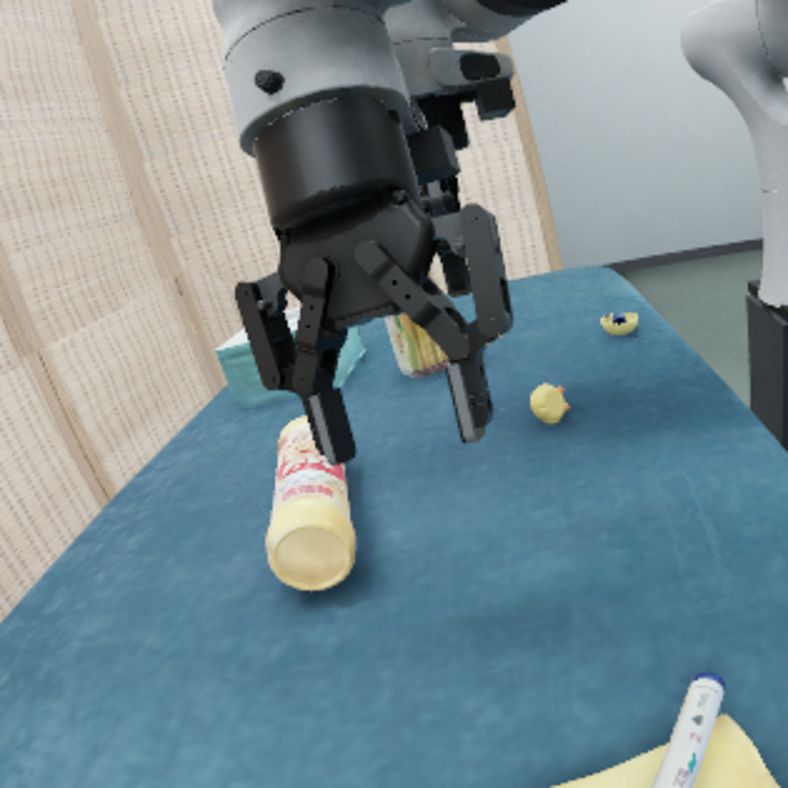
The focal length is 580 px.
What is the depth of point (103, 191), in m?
1.042
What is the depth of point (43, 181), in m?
0.868
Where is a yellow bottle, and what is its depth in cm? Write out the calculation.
Position in the image: (318, 496)
Opposite edges: (272, 502), (347, 502)
Apparent size = 347 − 272 = 75 px
Actual size ≈ 5.2 cm
Distance = focal length × actual size ÷ apparent size = 580 × 5.2 ÷ 75 = 40.2 cm
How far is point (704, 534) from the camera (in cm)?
32.0
